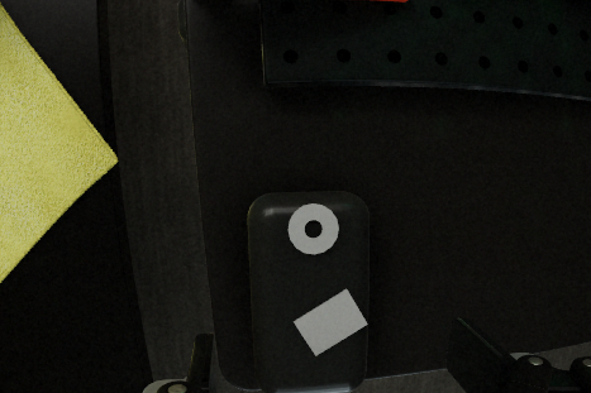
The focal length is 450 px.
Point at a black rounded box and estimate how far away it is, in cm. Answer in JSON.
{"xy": [299, 314], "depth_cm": 20.1}
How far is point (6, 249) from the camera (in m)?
0.34
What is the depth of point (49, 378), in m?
0.36
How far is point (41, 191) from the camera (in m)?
0.33
